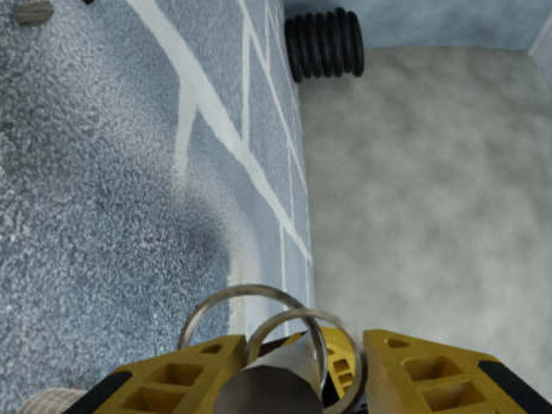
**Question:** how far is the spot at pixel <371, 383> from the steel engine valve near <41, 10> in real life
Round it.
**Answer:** That's roughly 32 cm.

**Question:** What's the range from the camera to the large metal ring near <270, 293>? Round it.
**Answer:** It's roughly 10 cm from the lens.

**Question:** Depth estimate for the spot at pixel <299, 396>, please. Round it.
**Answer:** Estimated at 3 cm.

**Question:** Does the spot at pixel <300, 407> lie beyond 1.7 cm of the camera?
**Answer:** Yep

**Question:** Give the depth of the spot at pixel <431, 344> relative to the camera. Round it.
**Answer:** 7 cm from the camera.

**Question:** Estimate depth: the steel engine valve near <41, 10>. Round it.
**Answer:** Its depth is about 19 cm.

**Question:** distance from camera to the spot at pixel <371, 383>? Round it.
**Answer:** Around 8 cm.

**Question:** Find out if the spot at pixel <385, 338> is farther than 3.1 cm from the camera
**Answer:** Yep

